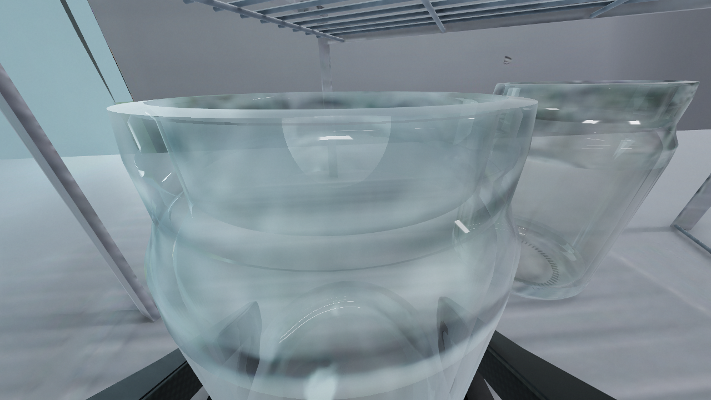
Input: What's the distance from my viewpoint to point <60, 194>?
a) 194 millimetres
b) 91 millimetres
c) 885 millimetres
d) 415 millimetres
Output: b)
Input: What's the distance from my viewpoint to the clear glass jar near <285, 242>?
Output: 20 millimetres
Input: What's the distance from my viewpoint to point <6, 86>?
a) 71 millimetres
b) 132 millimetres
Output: a)
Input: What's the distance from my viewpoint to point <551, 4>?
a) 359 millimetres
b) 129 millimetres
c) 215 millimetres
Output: b)
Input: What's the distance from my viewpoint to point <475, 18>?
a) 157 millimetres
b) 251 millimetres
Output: a)
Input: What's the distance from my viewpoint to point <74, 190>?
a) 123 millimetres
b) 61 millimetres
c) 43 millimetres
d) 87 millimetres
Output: d)
